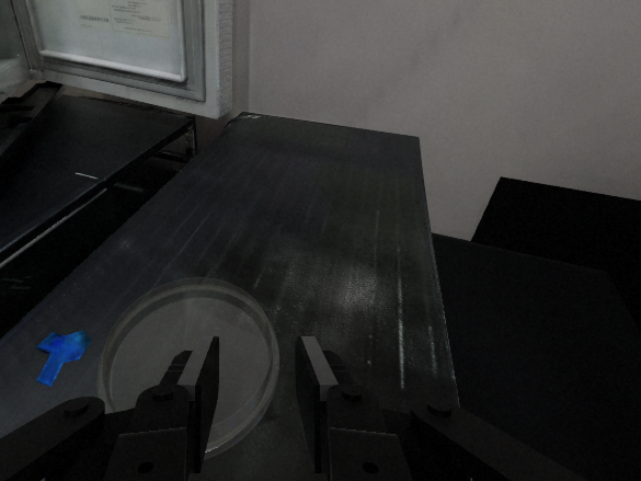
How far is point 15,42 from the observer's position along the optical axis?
0.36 metres

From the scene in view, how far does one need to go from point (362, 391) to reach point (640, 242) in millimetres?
597

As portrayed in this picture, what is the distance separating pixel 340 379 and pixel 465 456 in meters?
0.04

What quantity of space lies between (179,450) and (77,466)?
1.23 inches

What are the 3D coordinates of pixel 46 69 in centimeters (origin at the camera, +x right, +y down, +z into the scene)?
(-41.2, -25.6, 39.8)

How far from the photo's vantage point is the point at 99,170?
319 millimetres

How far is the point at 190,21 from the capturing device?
309 millimetres

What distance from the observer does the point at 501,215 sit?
1.813 feet

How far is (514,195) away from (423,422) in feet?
1.67

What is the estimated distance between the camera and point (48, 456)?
0.07 m

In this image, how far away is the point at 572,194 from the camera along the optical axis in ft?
1.70

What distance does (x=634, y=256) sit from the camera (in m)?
0.56

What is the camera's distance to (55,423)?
0.07 meters

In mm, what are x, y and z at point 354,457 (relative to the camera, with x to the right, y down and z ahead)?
(3, 33, 67)

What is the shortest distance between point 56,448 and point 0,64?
0.54 metres

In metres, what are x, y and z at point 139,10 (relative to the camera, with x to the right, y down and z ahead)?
(-0.212, -0.267, 0.317)

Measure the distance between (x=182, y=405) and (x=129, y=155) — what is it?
1.180ft

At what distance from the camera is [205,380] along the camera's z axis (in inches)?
4.00
